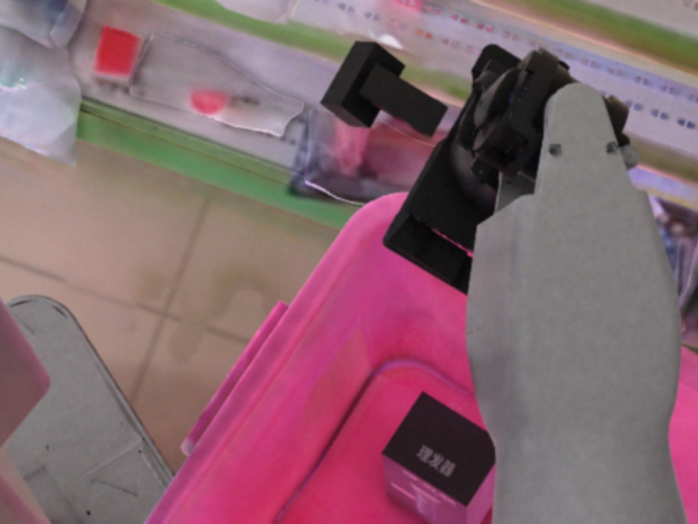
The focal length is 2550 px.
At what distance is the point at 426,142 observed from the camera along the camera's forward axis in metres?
2.587

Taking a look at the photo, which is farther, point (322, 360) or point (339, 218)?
point (339, 218)

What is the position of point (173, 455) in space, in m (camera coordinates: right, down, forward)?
(-0.184, 0.203, 2.679)

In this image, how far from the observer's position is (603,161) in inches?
50.59

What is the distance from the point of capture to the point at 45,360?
2445 mm

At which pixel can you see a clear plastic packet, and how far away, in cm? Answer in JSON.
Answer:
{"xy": [194, 76], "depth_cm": 259.6}

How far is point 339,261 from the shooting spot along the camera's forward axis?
1952 mm

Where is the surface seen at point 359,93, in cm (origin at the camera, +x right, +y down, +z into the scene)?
(0.6, -9.4, 142.2)

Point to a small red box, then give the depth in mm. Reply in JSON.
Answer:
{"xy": [106, 60], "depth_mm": 2594}

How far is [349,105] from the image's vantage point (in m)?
1.424

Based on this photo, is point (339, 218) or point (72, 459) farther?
point (339, 218)

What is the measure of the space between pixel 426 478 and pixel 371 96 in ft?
2.223

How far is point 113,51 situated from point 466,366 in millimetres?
605

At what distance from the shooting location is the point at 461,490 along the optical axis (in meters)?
2.040

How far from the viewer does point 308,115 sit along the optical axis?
2.597 metres

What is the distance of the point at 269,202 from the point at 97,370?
28.4cm

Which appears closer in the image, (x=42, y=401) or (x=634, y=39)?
(x=634, y=39)

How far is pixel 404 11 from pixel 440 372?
329 millimetres

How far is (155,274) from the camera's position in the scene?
2.730 metres
